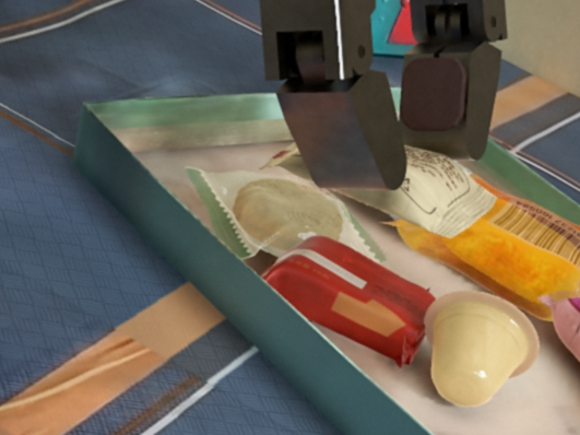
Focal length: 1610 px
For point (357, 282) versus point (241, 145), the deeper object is point (241, 145).
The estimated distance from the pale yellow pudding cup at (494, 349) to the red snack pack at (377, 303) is 5.7 centimetres.
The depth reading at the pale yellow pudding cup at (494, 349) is 65.9 centimetres.
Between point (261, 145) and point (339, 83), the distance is 22.9 centimetres.
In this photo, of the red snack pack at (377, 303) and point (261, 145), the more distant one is point (261, 145).
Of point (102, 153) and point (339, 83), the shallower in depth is point (339, 83).
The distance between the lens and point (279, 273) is 68.7 centimetres.
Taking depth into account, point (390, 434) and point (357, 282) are 10.4 centimetres apart.
